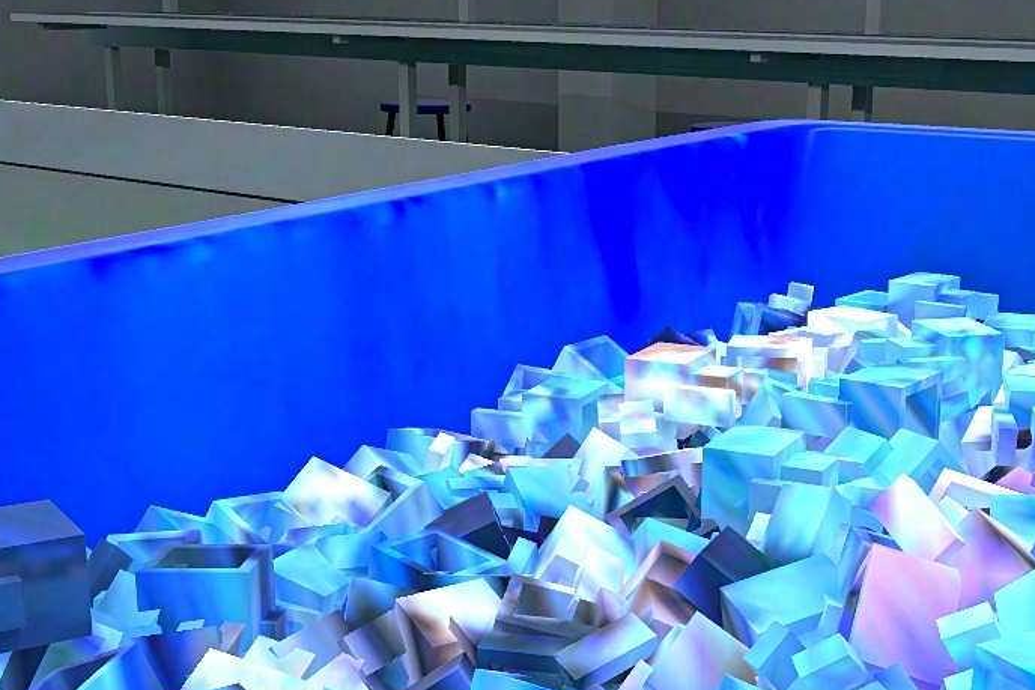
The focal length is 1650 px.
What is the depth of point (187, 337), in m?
0.271
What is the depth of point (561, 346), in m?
0.373
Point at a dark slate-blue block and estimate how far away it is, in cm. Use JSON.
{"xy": [42, 568], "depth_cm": 21.5}
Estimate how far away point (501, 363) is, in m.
0.353
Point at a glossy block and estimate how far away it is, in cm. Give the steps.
Location: (769, 354)
Edge pixels: (729, 339), (824, 371)
Apparent span = √((824 - 729)² + (371 - 339)²) = 100 px
Physical span ≈ 2.1 cm
Distance = focal length × physical span / apparent span = 1650 × 2.1 / 100 = 34.6 cm
